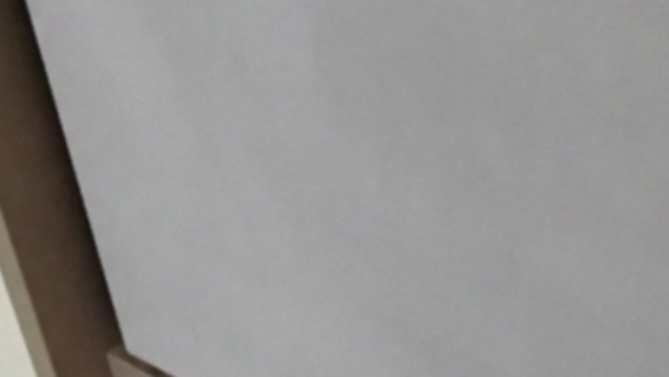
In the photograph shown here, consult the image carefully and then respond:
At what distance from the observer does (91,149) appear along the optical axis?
15.1cm

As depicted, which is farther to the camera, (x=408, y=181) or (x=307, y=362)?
(x=307, y=362)

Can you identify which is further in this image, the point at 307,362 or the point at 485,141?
the point at 307,362

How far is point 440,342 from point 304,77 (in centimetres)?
3.6

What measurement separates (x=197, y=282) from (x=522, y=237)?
63 mm

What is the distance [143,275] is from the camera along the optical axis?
0.517 feet

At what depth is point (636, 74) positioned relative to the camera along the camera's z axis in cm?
8.4

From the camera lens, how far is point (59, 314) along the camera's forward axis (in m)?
0.17

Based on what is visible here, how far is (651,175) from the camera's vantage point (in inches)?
3.44

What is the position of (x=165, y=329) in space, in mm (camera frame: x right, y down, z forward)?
(-29, 24, 161)

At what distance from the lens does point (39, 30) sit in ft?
0.48

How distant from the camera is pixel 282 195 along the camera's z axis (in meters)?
0.12

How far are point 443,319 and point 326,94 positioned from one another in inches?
1.17

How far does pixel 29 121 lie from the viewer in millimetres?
158

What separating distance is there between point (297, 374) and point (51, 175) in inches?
2.28

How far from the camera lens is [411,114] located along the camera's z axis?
103mm

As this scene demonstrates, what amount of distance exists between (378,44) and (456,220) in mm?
21

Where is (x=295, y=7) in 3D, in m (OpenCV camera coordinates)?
(-0.004, -0.020, 0.107)

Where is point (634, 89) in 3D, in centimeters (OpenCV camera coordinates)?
(2.6, -0.9, 8.5)

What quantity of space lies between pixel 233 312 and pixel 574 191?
0.07m

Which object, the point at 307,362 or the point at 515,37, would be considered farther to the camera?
the point at 307,362
